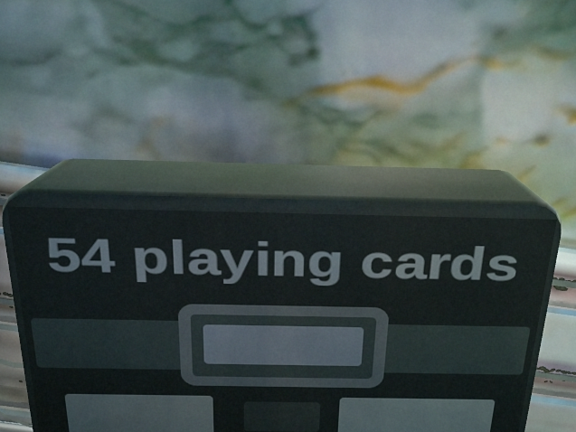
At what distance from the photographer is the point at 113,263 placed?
7.4cm

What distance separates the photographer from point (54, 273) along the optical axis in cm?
7.4

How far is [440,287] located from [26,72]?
12.0 cm

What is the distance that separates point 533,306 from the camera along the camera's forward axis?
7.5cm

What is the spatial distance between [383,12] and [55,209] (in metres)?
0.097

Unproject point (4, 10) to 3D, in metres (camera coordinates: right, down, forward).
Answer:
(-0.068, -0.050, 0.141)

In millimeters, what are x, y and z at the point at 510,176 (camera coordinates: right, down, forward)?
(32, -6, 82)

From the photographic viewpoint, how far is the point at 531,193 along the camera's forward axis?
0.074 m

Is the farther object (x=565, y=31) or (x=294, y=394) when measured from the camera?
(x=565, y=31)

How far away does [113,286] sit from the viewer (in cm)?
7.5

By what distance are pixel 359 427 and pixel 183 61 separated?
0.099 meters

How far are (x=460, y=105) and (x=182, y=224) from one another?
0.097m

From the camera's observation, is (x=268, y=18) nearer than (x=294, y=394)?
No

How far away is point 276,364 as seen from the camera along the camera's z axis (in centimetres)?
7.8

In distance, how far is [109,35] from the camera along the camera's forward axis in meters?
0.143

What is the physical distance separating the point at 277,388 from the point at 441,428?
0.95 inches

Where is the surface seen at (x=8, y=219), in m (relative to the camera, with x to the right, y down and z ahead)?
(-0.034, 0.000, 0.072)

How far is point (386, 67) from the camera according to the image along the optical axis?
0.142 metres

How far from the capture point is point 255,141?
0.150 m

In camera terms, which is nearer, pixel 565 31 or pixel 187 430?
pixel 187 430
